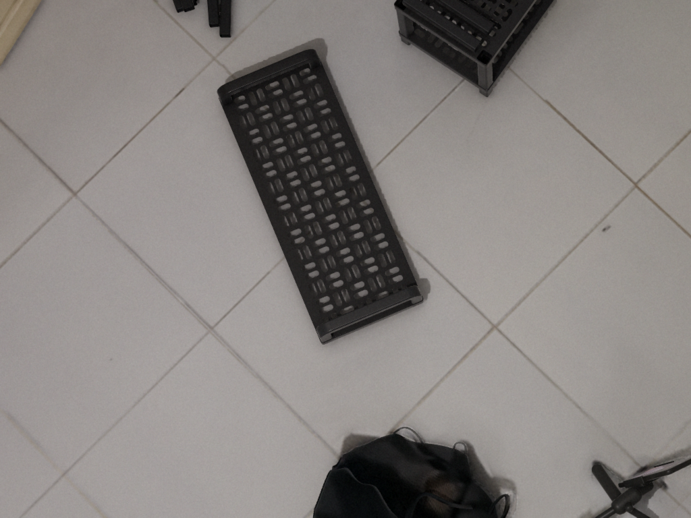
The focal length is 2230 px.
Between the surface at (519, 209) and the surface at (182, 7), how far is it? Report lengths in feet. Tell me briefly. Close to 3 feet.
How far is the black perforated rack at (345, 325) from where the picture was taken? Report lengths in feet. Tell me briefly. Roughly 14 feet from the viewpoint.
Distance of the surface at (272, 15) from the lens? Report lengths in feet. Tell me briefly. It's 15 feet away.
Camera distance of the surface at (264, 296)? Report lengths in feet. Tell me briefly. Roughly 15 feet.
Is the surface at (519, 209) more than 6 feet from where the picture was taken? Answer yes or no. yes
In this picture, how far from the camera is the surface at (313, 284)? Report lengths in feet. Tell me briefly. 15 feet from the camera.
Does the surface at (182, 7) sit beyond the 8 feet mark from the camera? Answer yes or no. yes
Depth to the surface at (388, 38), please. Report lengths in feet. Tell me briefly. Around 15 feet.
